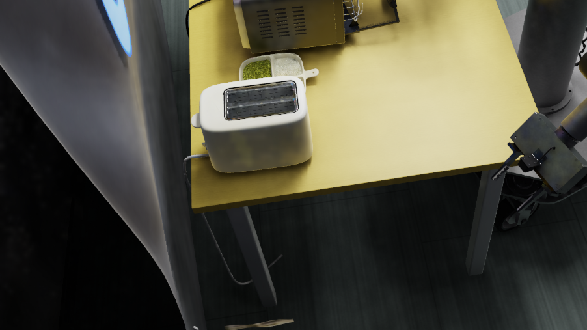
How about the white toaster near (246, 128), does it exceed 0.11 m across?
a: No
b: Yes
b
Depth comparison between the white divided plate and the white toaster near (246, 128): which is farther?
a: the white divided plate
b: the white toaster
a
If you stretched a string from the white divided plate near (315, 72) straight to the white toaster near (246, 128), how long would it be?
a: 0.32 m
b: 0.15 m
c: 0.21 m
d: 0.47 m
a
